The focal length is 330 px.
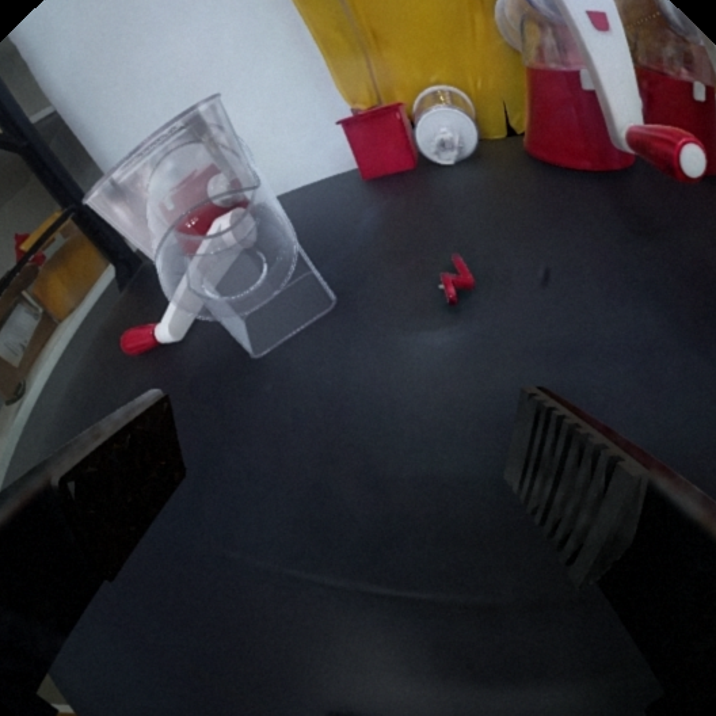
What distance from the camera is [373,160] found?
0.30 meters

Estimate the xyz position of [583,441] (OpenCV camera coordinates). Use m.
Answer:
(0.038, 0.014, 0.047)

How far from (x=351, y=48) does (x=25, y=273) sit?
2.166 ft

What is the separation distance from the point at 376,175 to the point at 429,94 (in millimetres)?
107

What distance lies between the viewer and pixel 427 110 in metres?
0.23

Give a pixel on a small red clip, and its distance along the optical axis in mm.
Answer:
[453,280], 175 mm

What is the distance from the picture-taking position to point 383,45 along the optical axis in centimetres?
24.0

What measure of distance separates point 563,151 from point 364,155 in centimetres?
19.0

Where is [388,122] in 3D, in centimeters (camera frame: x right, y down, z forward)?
(2.9, -22.7, 26.7)

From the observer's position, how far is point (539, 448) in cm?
6.0

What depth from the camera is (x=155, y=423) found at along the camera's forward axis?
6.2 cm

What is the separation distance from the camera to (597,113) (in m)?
0.16

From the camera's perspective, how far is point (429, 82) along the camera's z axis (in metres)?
0.27

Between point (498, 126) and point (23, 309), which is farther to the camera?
point (23, 309)

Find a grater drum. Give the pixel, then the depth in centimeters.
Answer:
[441, 105], 23.0 centimeters

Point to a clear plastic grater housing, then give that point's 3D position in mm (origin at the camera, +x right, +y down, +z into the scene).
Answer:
[219,208], at (-54, -59, 115)

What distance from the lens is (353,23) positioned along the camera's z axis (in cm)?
22.1

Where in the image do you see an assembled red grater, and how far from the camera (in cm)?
(577, 92), 15.8 cm

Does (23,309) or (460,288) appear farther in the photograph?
(23,309)

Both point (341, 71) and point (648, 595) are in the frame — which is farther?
point (341, 71)
